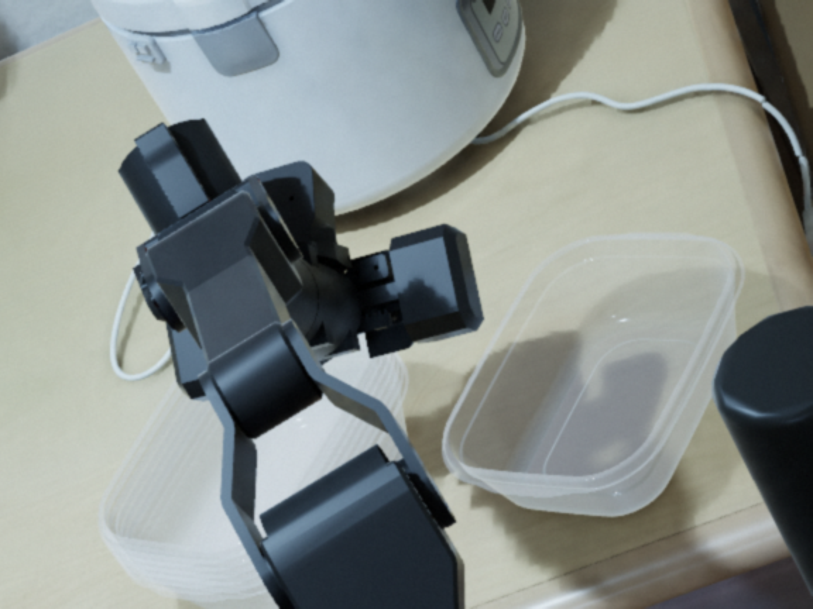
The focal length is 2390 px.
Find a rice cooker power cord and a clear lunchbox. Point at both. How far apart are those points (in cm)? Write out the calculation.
Rice cooker power cord: at (692, 88), depth ≈ 164.0 cm
Clear lunchbox: at (575, 412), depth ≈ 147.3 cm
Offset in the image plane ≈ 23.8 cm
Depth offset = 164.0 − 147.3 = 16.7 cm
Straight-line distance = √(offset in the image plane² + depth offset²) = √(23.8² + 16.7²) = 29.1 cm
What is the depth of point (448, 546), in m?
0.995
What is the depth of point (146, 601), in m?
1.538
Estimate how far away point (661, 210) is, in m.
1.577
